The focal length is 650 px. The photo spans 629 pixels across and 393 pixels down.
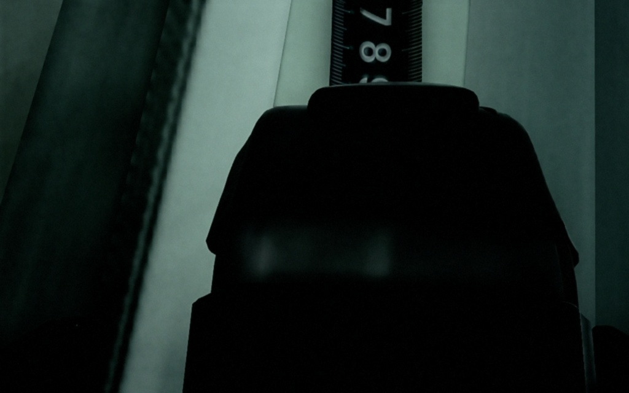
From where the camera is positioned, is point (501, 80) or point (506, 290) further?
point (501, 80)

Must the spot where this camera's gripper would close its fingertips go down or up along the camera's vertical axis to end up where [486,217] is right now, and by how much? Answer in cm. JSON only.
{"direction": "up", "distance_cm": 2.2}

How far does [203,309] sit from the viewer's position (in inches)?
2.77

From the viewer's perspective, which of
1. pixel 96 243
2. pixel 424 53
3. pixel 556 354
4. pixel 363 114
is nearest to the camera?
pixel 556 354

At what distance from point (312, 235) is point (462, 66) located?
110 mm

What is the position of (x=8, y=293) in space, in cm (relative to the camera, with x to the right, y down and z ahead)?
(-5.3, 1.7, 11.1)

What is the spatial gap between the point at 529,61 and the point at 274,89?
0.07 m

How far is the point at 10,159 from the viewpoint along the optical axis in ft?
0.32

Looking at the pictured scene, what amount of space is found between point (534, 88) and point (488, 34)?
1.9 cm

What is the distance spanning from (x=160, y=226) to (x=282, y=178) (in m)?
0.09

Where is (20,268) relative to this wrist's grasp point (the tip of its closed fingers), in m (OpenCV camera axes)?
(-0.054, -0.011, 0.018)

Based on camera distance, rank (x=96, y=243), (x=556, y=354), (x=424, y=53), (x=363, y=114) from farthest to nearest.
(x=424, y=53) → (x=96, y=243) → (x=363, y=114) → (x=556, y=354)

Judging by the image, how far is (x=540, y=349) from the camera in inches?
2.46

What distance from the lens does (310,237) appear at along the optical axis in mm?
70

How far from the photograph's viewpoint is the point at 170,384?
145 mm

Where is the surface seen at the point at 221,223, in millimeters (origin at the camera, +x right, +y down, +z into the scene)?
(-11, 3, 75)

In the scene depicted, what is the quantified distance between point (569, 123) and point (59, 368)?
13.2cm

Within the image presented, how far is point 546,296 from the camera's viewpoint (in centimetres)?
6.6

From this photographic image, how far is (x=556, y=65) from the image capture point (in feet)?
0.56

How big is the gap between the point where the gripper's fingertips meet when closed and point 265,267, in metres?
0.03

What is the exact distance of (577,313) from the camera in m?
0.07

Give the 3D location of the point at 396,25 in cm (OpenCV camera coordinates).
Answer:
(2.1, -4.3, 16.4)

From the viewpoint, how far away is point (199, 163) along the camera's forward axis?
162 millimetres

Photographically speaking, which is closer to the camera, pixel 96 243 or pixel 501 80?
pixel 96 243

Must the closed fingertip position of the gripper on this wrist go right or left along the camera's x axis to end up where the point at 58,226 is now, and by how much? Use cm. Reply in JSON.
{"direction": "left", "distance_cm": 5.3}

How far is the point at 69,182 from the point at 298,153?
0.237ft

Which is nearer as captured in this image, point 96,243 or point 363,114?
point 363,114
